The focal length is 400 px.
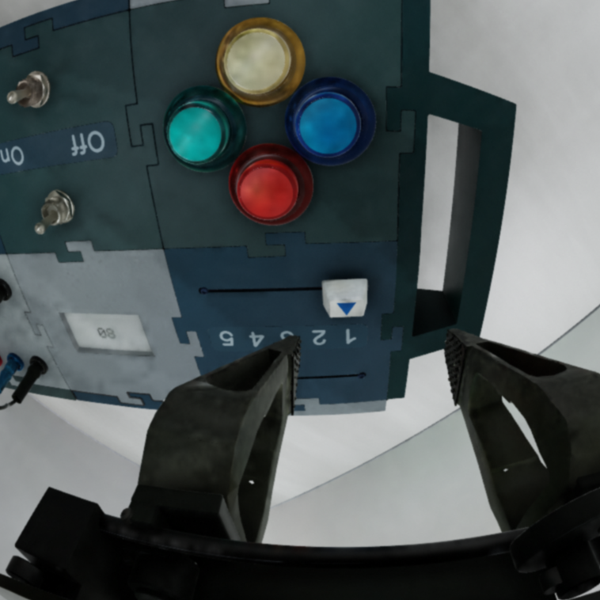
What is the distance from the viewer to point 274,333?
19.3 cm

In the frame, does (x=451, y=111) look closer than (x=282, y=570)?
No

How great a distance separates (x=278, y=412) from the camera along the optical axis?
12.7cm

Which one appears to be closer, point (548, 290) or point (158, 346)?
point (158, 346)

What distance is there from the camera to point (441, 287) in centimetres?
27.9

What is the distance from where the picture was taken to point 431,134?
215 millimetres

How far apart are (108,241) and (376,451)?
343mm

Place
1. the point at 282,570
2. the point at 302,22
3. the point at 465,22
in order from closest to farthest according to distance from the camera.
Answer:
the point at 282,570 → the point at 302,22 → the point at 465,22

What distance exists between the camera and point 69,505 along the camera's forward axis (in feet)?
0.216

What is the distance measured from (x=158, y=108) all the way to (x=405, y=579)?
0.165m

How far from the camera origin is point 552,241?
0.253m

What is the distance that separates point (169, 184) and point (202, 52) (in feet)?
0.177

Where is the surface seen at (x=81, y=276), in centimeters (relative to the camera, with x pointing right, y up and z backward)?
(-11.0, 0.8, -18.1)

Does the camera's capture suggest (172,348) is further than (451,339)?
Yes

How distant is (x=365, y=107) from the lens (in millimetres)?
127

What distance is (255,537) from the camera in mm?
98

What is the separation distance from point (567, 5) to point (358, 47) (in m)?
0.172

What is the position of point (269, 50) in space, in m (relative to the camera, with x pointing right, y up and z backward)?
(-0.012, 0.080, -0.112)

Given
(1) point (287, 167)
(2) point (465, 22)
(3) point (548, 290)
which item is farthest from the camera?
(3) point (548, 290)

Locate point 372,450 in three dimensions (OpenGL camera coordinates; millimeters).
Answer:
(72, -161, -402)

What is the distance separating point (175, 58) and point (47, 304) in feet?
0.488

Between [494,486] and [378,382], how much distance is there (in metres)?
0.112

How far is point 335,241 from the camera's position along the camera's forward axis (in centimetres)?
16.3
